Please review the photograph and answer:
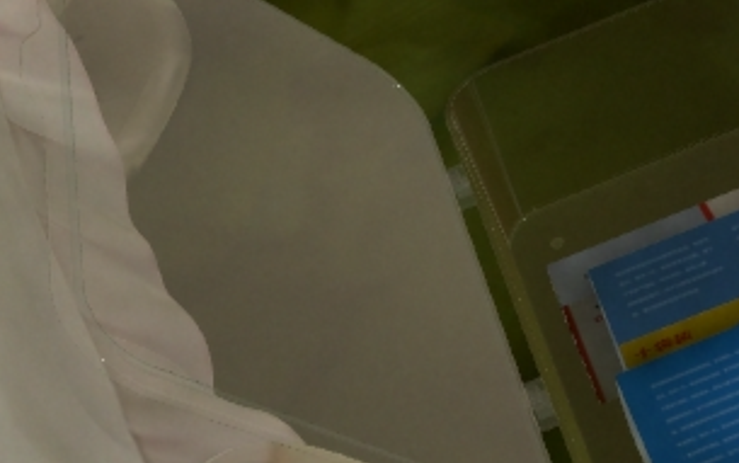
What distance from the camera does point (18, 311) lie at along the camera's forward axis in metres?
0.447

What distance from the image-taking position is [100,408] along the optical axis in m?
0.456

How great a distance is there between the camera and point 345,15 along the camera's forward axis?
78.6 cm

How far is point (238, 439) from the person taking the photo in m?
0.481

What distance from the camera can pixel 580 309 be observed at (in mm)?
518

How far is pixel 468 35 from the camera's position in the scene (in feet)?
2.425

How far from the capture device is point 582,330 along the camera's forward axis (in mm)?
525

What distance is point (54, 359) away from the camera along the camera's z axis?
1.481 feet

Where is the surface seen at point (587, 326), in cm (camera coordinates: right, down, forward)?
(8.0, 3.5, 52.4)

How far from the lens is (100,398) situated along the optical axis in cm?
46.2

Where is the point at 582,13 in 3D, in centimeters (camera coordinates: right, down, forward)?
(10.8, -11.1, 72.0)
